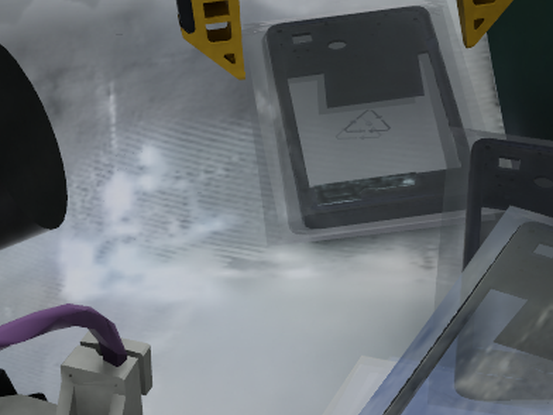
The spot at pixel 33,326 appears at a camera distance of 0.760 meters.
The estimated depth of the spot at pixel 16,126 from the camera is 0.812 meters.
The z-distance from the camera to the spot at pixel 535,17 is 1.369 meters.
The estimated depth of the spot at pixel 514,65 from the camera is 1.335 meters.
